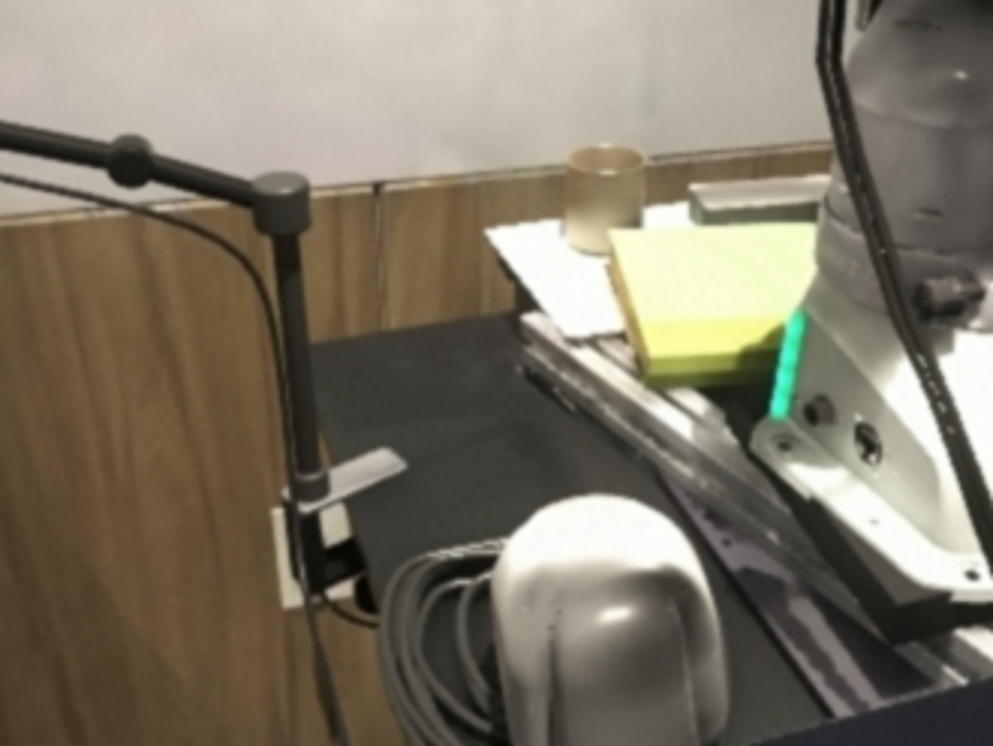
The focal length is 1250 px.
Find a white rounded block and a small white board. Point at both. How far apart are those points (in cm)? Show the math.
White rounded block: pixel (594, 723), depth ≈ 52.6 cm
Small white board: pixel (528, 251), depth ≈ 97.1 cm
Difference across the image ≈ 21.5 cm
Depth difference = 97.1 - 52.6 = 44.5 cm
Total distance = √(difference across the image² + depth difference²) = √(21.5² + 44.5²) = 49.4 cm
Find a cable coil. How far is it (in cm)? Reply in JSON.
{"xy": [401, 657], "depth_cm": 63.7}
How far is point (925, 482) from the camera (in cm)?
62.2
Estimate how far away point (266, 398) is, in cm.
135.5
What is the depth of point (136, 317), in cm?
126.4
